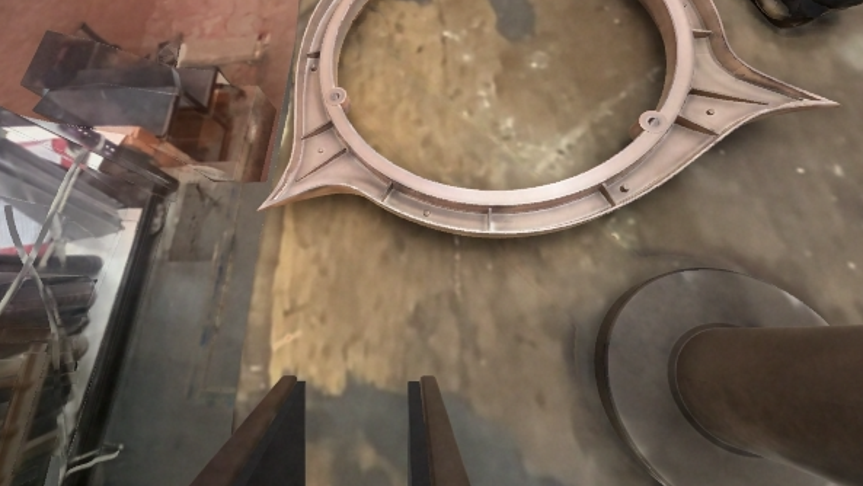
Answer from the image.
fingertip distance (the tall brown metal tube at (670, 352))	135 mm
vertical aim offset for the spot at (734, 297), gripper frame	up 21 mm
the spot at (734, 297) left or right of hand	right
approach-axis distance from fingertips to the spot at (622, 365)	57 mm
